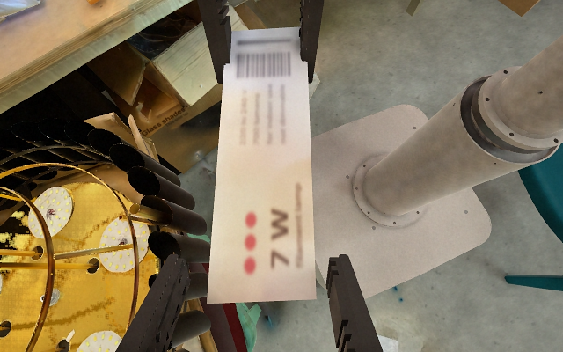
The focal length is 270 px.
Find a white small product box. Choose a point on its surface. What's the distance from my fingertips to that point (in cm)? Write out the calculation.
Where the fingertips would meet: pixel (259, 270), depth ≈ 10.4 cm
White small product box: pixel (252, 150), depth ≈ 11.1 cm
Ahead = object depth − fingertip depth = 11.1 − 10.4 = 0.7 cm
Right of the fingertips ≈ -0.3 cm
Down from the fingertips ≈ -4.8 cm
Total distance = √(ahead² + right² + down²) = √(0.7² + (-0.3)² + (-4.8)²) = 4.9 cm
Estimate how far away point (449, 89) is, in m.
1.361
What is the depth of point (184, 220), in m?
0.352
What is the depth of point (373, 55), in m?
1.421
